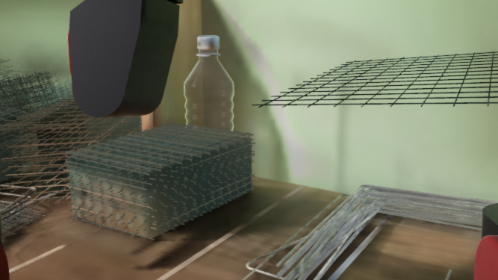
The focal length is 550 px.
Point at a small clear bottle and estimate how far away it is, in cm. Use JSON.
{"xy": [210, 107], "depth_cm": 51.0}
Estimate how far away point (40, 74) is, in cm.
64.0
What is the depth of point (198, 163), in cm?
43.9
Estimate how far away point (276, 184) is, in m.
0.531
